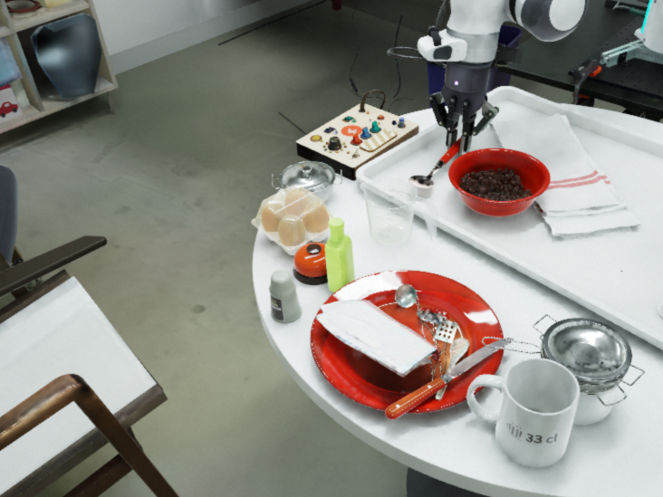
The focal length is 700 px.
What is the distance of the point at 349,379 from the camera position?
893mm

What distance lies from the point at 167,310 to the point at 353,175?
40.99 inches

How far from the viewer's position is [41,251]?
7.711 ft

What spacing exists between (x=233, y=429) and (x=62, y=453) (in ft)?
1.930

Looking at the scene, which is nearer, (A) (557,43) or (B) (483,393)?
(B) (483,393)

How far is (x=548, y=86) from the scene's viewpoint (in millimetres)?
3031

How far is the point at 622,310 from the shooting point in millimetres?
974

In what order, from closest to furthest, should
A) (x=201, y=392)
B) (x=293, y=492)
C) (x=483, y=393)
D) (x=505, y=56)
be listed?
(x=483, y=393) < (x=505, y=56) < (x=293, y=492) < (x=201, y=392)

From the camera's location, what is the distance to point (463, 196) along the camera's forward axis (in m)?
1.141

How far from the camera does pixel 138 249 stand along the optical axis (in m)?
2.327

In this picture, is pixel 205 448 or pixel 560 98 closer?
pixel 205 448

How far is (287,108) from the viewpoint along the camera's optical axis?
118.87 inches

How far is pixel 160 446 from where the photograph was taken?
1723mm

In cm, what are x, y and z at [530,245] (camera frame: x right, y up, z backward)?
(31.0, 0.4, -109.2)

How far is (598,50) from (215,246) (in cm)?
130.9

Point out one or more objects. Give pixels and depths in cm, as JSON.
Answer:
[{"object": "spoon", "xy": [446, 157], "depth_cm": 125.6}, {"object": "chair", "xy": [27, 348], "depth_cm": 144.8}, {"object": "red bowl", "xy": [536, 171], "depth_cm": 117.0}, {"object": "white mug", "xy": [555, 393], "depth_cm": 81.7}, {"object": "folded napkin", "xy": [402, 345], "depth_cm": 89.8}, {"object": "clear measuring cup", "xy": [394, 196], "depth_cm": 113.2}]

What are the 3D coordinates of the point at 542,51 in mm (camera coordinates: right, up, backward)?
(487, 455, -1611)

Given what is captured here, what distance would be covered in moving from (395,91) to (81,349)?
2.033 metres
